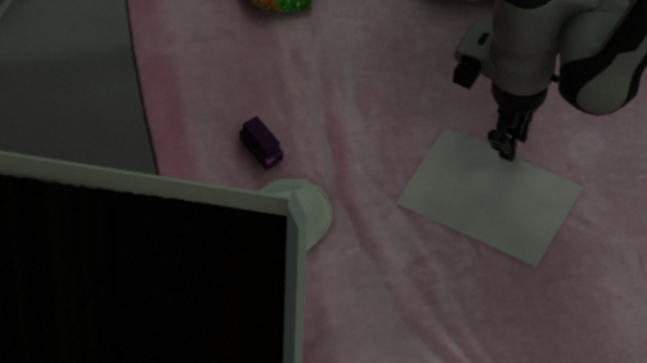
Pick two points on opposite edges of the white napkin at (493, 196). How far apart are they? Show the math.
Actual span ≈ 21.0 cm
Opposite edges: (420, 164), (559, 226)
Apparent span = √((559 − 420)² + (226 − 164)²) = 152 px
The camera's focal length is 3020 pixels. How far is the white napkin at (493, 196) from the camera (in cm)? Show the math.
Depth = focal length × actual span / apparent span = 3020 × 21.0 / 152 = 417.2 cm
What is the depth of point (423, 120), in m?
4.199
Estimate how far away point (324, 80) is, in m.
4.243
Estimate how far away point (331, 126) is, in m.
4.192
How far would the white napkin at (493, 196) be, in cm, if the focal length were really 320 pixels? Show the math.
Depth = focal length × actual span / apparent span = 320 × 21.0 / 152 = 44.2 cm
